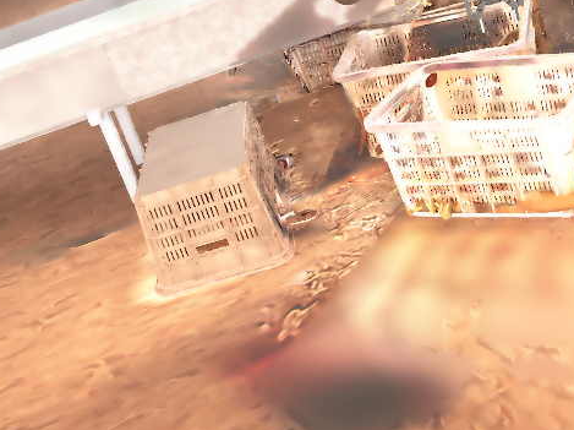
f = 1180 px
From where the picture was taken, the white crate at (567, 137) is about 263cm away.
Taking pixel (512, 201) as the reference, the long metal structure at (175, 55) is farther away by 55cm.
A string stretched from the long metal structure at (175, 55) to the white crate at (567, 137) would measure 121cm.
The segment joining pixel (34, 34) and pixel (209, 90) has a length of 75cm.
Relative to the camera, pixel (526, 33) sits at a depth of 311cm.
